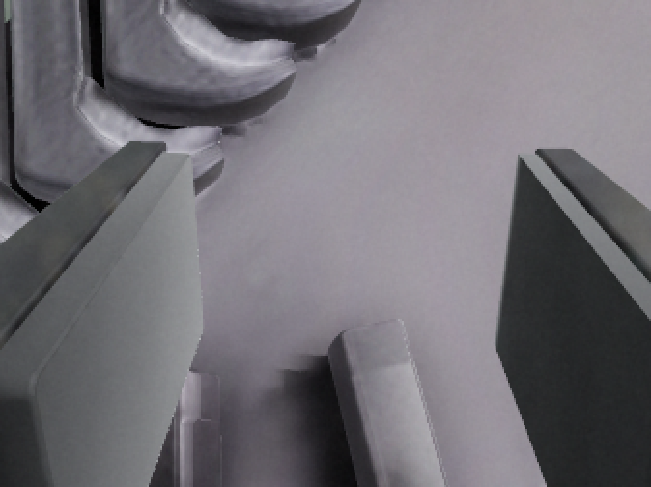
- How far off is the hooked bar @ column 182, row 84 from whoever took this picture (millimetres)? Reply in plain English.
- The camera is 130 mm from the hooked bar @ column 182, row 84.
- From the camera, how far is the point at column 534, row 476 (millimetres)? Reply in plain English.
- About 143 mm.
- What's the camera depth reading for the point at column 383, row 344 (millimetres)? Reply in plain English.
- It's 124 mm away.
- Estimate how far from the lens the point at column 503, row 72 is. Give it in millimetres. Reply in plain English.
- 168 mm.
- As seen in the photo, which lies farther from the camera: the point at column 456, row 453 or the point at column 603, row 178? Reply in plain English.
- The point at column 456, row 453 is deeper.
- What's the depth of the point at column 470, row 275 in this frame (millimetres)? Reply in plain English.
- The point at column 470, row 275 sits about 153 mm away.
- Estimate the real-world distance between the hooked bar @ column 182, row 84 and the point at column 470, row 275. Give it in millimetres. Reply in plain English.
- About 76 mm.
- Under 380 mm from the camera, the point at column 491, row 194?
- Yes.
